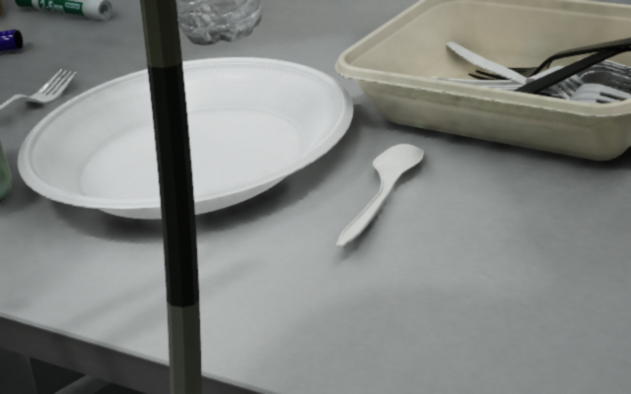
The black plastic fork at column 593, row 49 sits 84.1 cm from the camera.
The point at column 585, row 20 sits 89.1 cm from the camera.
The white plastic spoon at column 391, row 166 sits 81.0 cm from the camera.
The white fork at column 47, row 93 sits 102.9 cm from the camera.
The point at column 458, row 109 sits 82.4 cm from the camera.
